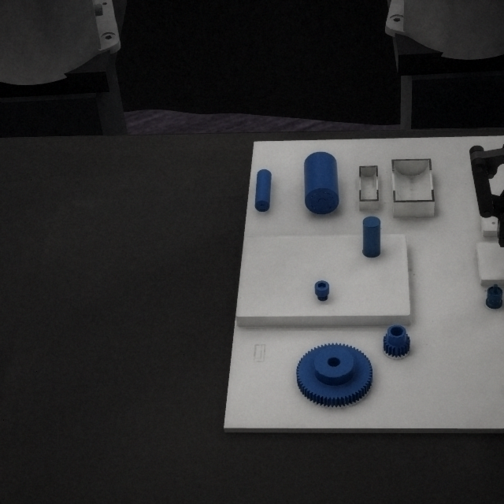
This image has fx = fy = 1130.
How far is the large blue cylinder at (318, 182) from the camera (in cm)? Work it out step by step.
True span ≈ 3.3 cm
Edge pixels: (304, 183), (337, 182)
Apparent span = √((337 − 304)² + (183 − 182)²) = 33 px
Depth = focal length × true span / apparent span = 1130 × 3.3 / 33 = 113.0 cm
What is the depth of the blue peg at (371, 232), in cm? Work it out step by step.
True span ≈ 3.9 cm
Edge pixels: (371, 216), (371, 257)
Apparent span = 257 − 216 = 41 px
Depth = focal length × true span / apparent span = 1130 × 3.9 / 41 = 107.5 cm
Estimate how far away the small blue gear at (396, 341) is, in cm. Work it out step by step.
True span ≈ 2.6 cm
Edge pixels: (396, 325), (396, 356)
Apparent span = 356 − 325 = 31 px
Depth = focal length × true span / apparent span = 1130 × 2.6 / 31 = 94.8 cm
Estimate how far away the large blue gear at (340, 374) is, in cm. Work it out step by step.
True span ≈ 6.3 cm
Edge pixels: (296, 374), (372, 374)
Apparent span = 372 − 296 = 76 px
Depth = focal length × true span / apparent span = 1130 × 6.3 / 76 = 93.7 cm
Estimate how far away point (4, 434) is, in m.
0.927
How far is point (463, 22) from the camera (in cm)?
122.8
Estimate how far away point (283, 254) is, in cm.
103.4
